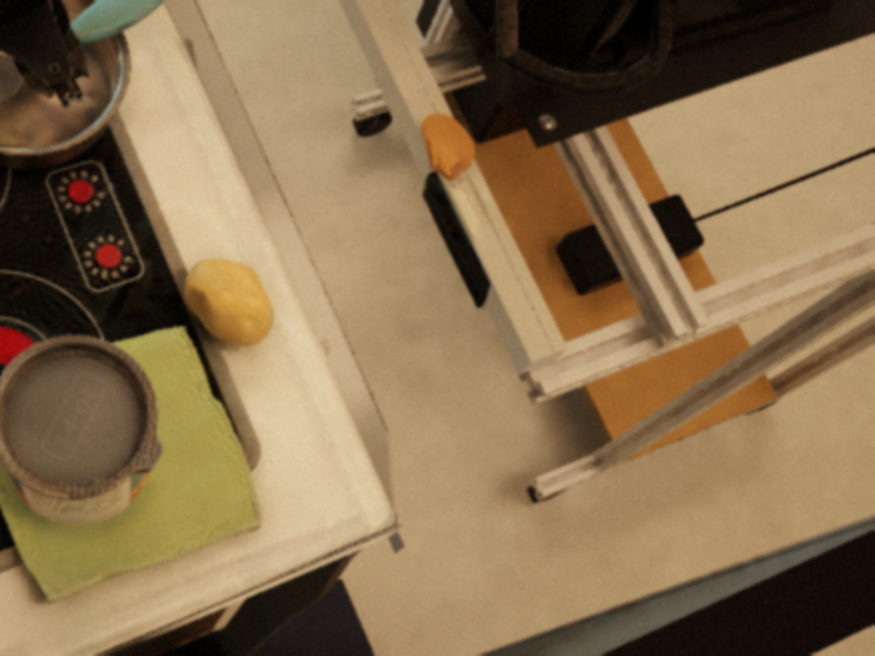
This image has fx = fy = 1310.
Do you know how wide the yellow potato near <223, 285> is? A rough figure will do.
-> 0.03 m
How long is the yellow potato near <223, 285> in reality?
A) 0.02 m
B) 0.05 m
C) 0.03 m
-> B
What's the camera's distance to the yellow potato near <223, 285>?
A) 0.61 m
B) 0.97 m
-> A
